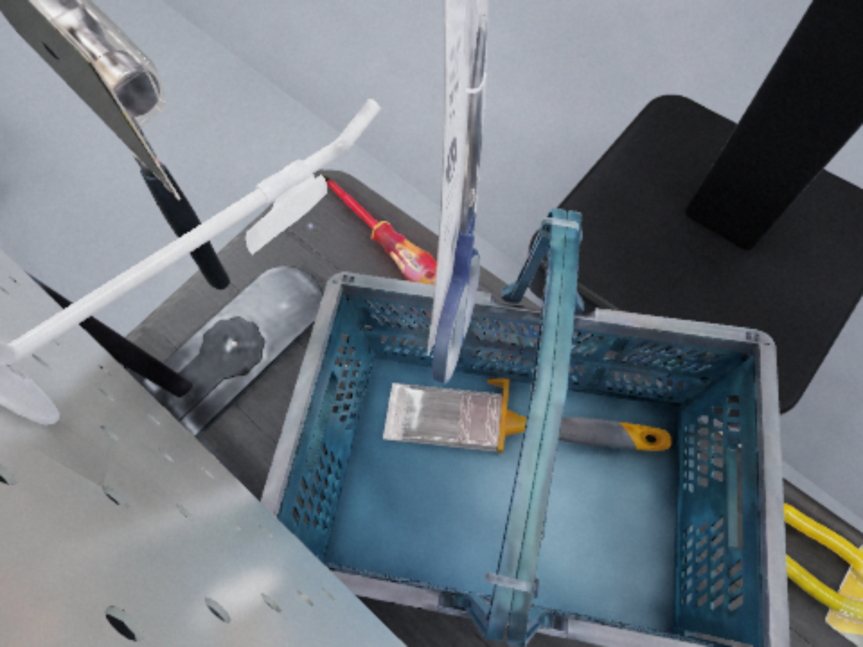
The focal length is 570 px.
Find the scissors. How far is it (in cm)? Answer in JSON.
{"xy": [464, 36], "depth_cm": 19.0}
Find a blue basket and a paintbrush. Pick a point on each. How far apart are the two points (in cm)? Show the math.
Blue basket: at (556, 554), depth ≈ 46.0 cm
Paintbrush: at (453, 410), depth ≈ 49.4 cm
Offset across the image ≈ 13.7 cm
Depth offset = 49.4 - 46.0 = 3.4 cm
Distance = √(offset across the image² + depth offset²) = √(13.7² + 3.4²) = 14.1 cm
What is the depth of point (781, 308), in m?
1.083
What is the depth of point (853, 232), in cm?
114.2
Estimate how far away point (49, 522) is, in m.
0.078
